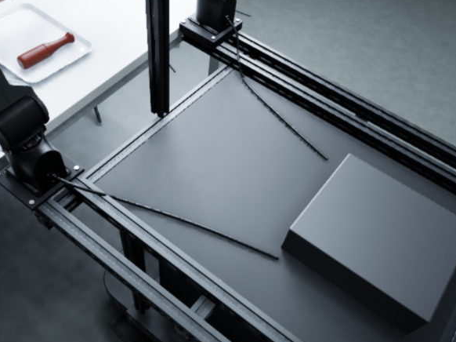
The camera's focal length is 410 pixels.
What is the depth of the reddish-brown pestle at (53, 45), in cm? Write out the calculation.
Real size ≈ 14.5 cm
Endpoints: (18, 64), (73, 35)
Apparent size = sqrt((73 - 18)^2 + (64 - 35)^2) = 62 px
Distance = focal length * real size / apparent size = 410 * 14.5 / 62 = 95.9 cm
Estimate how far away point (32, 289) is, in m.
1.422
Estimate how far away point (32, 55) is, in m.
0.897
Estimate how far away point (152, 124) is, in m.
0.910
